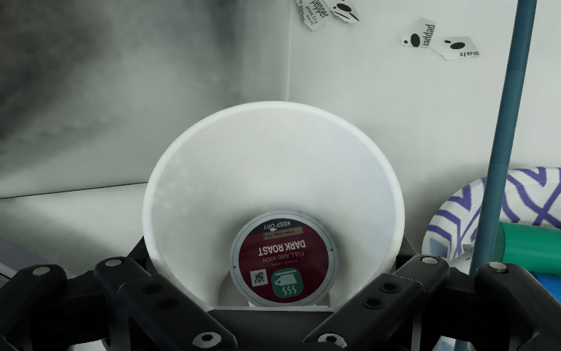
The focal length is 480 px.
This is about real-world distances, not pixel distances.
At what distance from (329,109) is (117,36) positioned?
17.1 centimetres

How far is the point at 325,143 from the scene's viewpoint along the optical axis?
19.2 centimetres

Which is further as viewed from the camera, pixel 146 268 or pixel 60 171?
pixel 60 171

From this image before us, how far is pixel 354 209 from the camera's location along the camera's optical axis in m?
0.200

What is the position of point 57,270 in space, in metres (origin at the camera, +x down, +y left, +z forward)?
(0.027, 0.064, 0.137)

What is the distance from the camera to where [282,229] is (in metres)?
0.226

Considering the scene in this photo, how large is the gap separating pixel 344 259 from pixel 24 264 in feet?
0.512

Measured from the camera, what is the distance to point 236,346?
0.097 meters

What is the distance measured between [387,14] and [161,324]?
340mm

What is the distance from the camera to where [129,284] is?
12.1cm

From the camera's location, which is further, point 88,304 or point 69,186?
point 69,186

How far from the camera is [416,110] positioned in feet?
1.102

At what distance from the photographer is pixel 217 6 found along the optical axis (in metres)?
0.193

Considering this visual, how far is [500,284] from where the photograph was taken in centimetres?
12.8

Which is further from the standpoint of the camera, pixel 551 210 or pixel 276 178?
pixel 551 210

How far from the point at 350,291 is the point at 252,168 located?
0.067 metres

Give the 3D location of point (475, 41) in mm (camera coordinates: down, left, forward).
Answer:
(-103, -150, 370)

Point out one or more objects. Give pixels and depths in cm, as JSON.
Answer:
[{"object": "power cord", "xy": [491, 202], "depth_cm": 21.0}, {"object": "coffee pod", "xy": [269, 248], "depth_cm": 22.0}, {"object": "torn sachet", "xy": [455, 45], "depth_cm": 36.4}]
